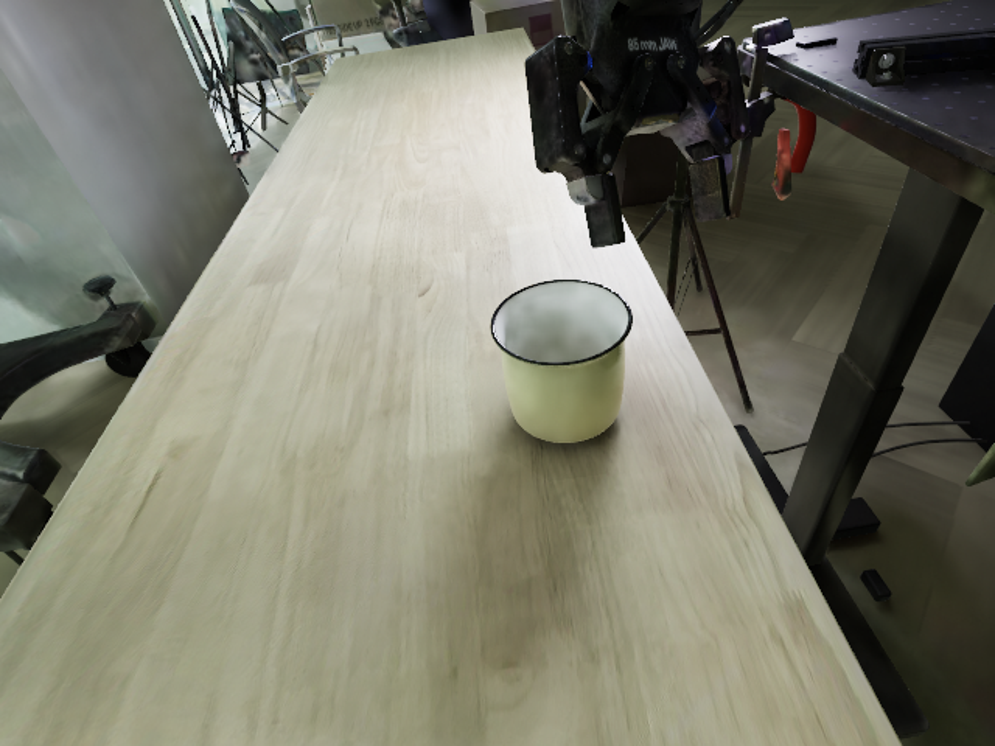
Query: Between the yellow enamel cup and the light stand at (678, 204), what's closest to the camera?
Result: the yellow enamel cup
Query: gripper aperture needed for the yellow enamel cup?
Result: 8.3 centimeters
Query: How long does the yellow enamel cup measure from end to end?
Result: 12.0 centimeters
